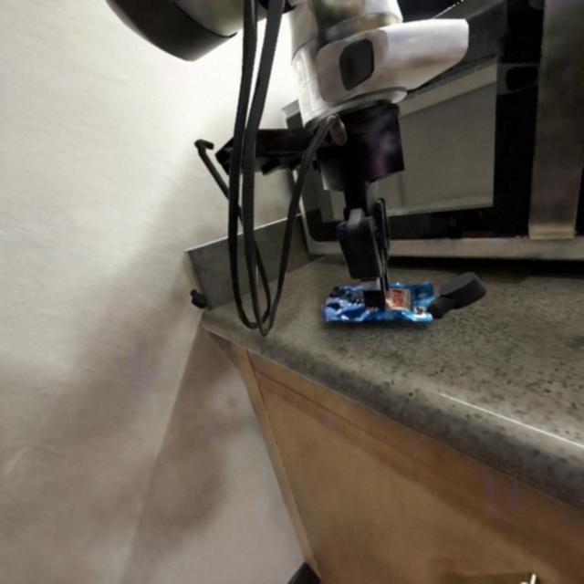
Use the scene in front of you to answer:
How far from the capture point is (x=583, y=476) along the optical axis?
0.434ft

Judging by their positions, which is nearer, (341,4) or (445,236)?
(341,4)

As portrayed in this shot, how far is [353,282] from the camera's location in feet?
1.374

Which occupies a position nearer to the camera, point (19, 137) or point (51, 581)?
point (19, 137)

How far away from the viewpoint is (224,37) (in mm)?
174

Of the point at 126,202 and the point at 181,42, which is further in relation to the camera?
the point at 126,202

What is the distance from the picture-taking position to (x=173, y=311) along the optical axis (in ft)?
1.385

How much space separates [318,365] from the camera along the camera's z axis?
0.849 ft

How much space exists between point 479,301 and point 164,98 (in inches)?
18.58

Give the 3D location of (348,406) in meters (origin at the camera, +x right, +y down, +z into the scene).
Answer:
(0.062, 0.127, 0.306)

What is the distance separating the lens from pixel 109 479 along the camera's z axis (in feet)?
1.281

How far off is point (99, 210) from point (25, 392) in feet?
0.761

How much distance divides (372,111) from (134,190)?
316mm

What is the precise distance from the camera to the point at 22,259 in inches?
12.00

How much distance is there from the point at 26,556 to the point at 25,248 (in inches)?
14.85

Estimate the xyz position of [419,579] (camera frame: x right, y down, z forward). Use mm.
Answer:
(158, 358, 342)

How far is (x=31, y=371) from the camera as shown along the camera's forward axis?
321mm
